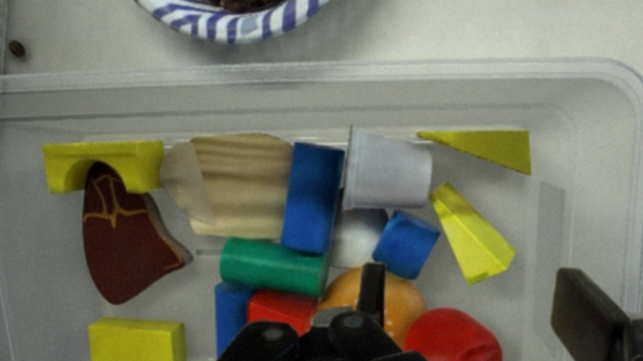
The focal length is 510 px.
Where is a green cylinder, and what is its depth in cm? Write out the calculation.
Position in the image: (307, 280)
Opposite edges: (220, 257), (327, 275)
Size in the image = sqrt((327 - 220)^2 + (275 - 257)^2) = 109 px
Real size: about 6.5 cm
Depth = focal length * real size / size in the image = 510 * 6.5 / 109 = 30.4 cm
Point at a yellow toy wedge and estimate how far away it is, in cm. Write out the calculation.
Position in the image: (473, 254)
Opposite edges: (457, 190), (494, 274)
Size in the image = sqrt((494 - 457)^2 + (274 - 190)^2) = 92 px
Real size: about 5.4 cm
Depth = focal length * real size / size in the image = 510 * 5.4 / 92 = 29.9 cm
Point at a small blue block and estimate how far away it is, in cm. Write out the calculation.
Position in the image: (407, 245)
Opposite edges: (392, 272), (419, 217)
Size in the image = sqrt((419 - 392)^2 + (272 - 217)^2) = 61 px
Real size: about 3.7 cm
Depth = focal length * real size / size in the image = 510 * 3.7 / 61 = 30.9 cm
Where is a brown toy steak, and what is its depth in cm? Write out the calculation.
Position in the image: (124, 272)
Opposite edges: (86, 176), (152, 284)
Size in the image = sqrt((152 - 86)^2 + (284 - 176)^2) = 127 px
Real size: about 7.8 cm
Depth = focal length * real size / size in the image = 510 * 7.8 / 127 = 31.3 cm
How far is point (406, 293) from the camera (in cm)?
30.0
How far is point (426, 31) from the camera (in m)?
0.286
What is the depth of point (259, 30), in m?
0.261
